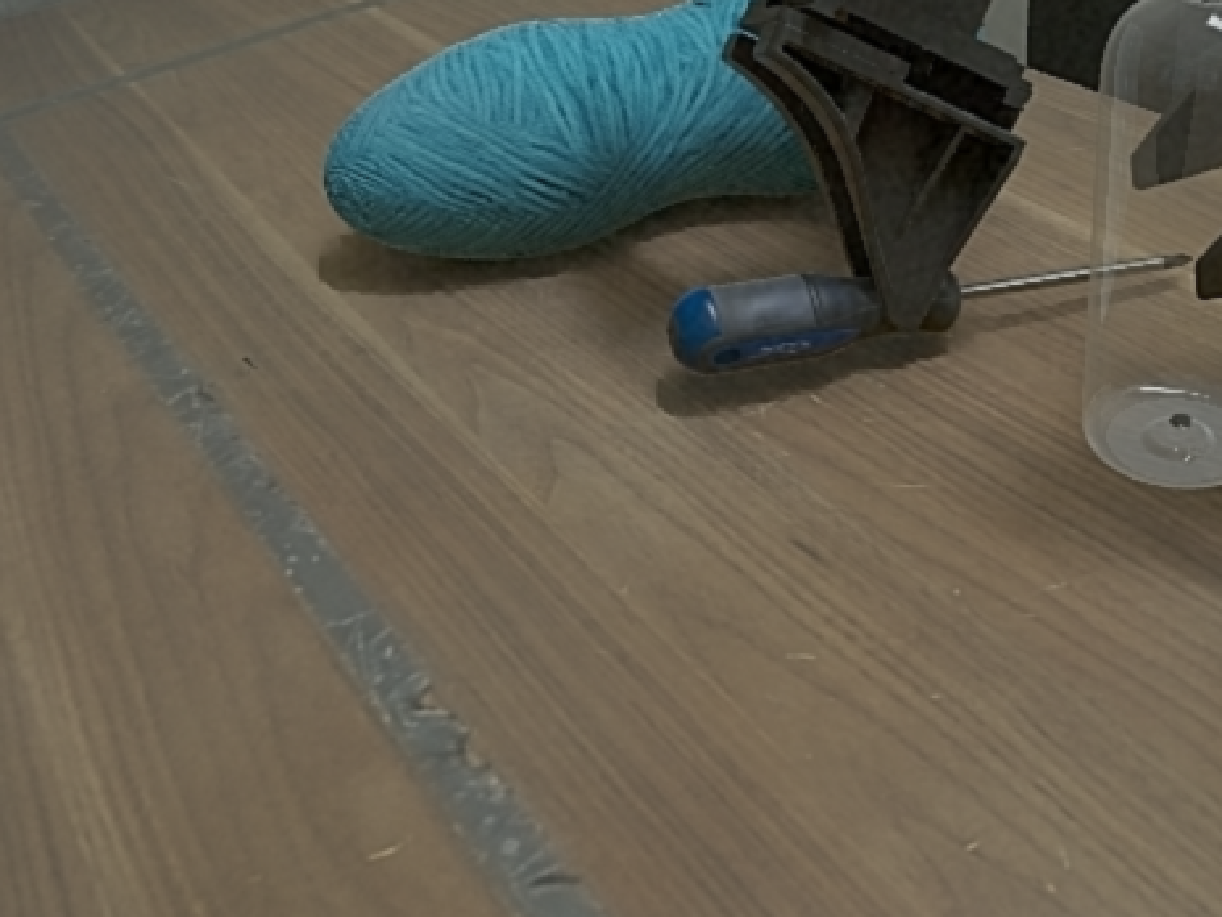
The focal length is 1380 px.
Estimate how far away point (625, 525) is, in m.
0.478
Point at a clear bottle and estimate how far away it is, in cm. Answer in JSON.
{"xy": [1215, 38], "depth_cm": 35.1}
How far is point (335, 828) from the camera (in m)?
0.387
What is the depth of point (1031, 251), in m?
0.594
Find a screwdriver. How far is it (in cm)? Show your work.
Location: (730, 333)
Opposite edges: (669, 338), (881, 304)
Span in the image = sqrt((881 - 669)^2 + (338 - 304)^2) = 215 px
True span ≈ 8.2 cm
Distance = focal length * true span / span in the image = 1380 * 8.2 / 215 = 52.6 cm
